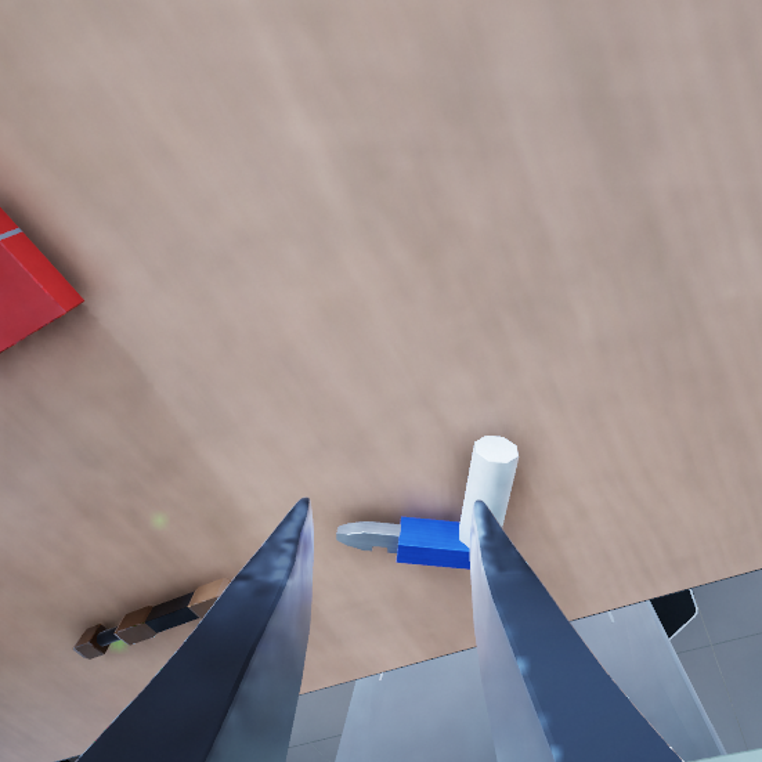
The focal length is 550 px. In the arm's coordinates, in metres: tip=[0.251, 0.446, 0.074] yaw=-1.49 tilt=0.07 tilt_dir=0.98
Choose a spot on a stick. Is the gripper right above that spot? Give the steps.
Stick: at (184, 613)
Spot straight below the gripper: (412, 398)
Error right in the image ≈ -0.079 m
Error up in the image ≈ -0.084 m
Image right, in the arm's axes = (cos(yaw), sin(yaw)) = (cos(-1.49), sin(-1.49)) = (0.081, -0.997)
Image up, in the arm's axes = (-sin(yaw), cos(yaw)) = (0.997, 0.081)
Move = error right * image right + error up * image up = -0.079 * (0.081, -0.997) + (-0.084) * (0.997, 0.081) = (-0.090, 0.072) m
Goal = tip + move = (0.251, 0.446) + (-0.090, 0.072) = (0.161, 0.518) m
Length of the move = sqrt((-0.090)^2 + 0.072^2) = 0.115 m
Lined up (within 0.02 m)? 0.115 >= 0.02, so no
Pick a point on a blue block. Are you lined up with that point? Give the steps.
Blue block: at (426, 551)
Spot straight below the gripper: (412, 398)
Error right in the image ≈ 0.004 m
Error up in the image ≈ -0.046 m
Image right, in the arm's axes = (cos(yaw), sin(yaw)) = (cos(-1.49), sin(-1.49)) = (0.081, -0.997)
Image up, in the arm's axes = (-sin(yaw), cos(yaw)) = (0.997, 0.081)
Move = error right * image right + error up * image up = 0.004 * (0.081, -0.997) + (-0.046) * (0.997, 0.081) = (-0.046, -0.008) m
Goal = tip + move = (0.251, 0.446) + (-0.046, -0.008) = (0.205, 0.438) m
Length of the move = sqrt((-0.046)^2 + (-0.008)^2) = 0.047 m
Lined up (within 0.02 m)? 0.047 >= 0.02, so no
